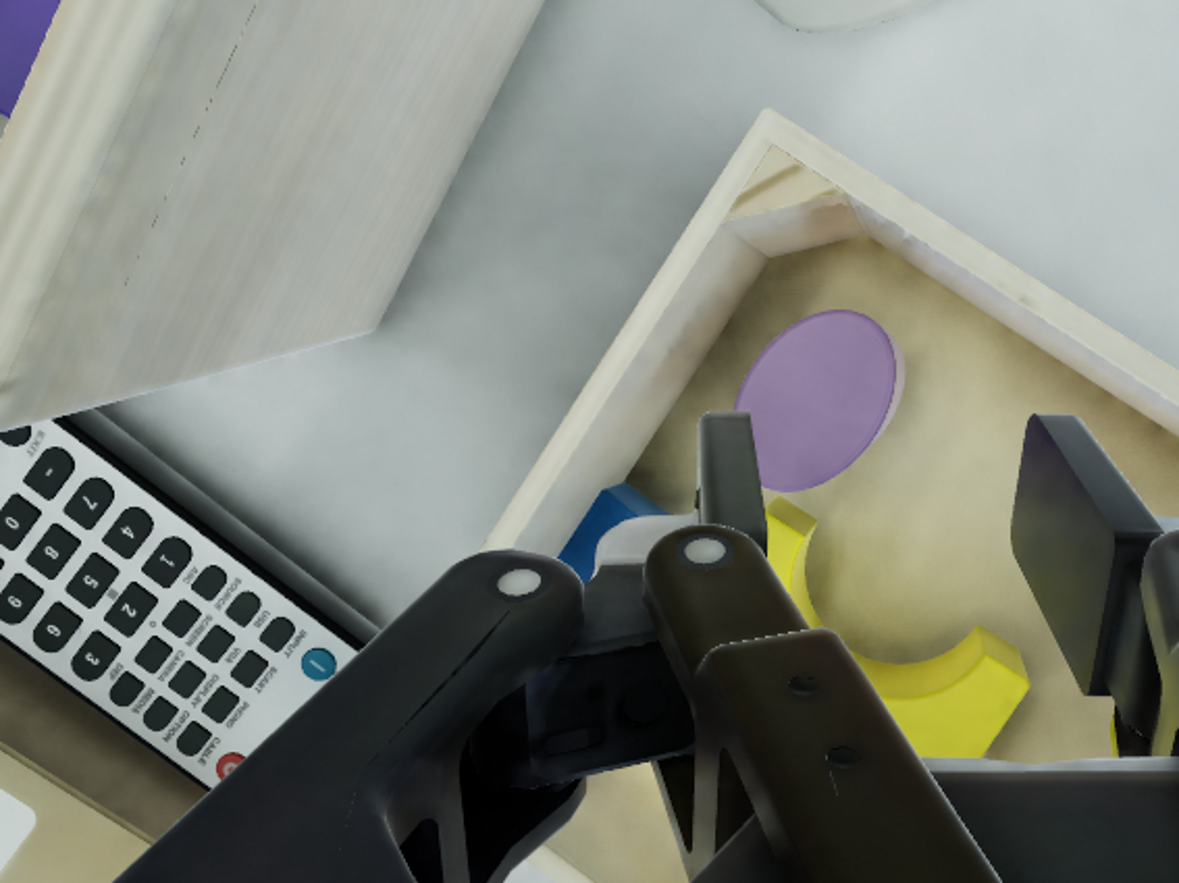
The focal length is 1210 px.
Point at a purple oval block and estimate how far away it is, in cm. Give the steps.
Location: (847, 366)
Edge pixels: (765, 349), (867, 450)
Size in the image = sqrt((867 - 765)^2 + (450 - 349)^2) = 144 px
Physical size: about 2.4 cm
Depth = focal length * physical size / size in the image = 1210 * 2.4 / 144 = 20.2 cm
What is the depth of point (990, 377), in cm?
25.0
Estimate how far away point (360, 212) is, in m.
0.208
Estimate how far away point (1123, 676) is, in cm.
13.4
